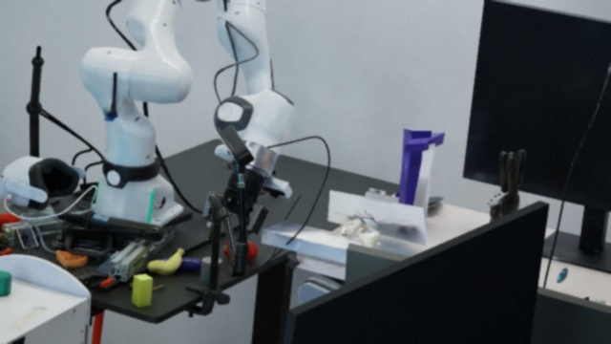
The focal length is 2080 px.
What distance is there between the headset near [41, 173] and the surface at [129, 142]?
0.31 metres
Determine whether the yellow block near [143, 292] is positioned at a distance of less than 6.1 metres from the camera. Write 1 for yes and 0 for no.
1
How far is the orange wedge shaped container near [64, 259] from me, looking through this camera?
4.48 metres
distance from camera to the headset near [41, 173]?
4.80 metres
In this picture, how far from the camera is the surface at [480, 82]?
4.56 metres
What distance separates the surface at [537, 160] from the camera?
4.55 metres
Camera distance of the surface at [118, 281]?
4.44 metres
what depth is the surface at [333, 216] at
4.51 metres
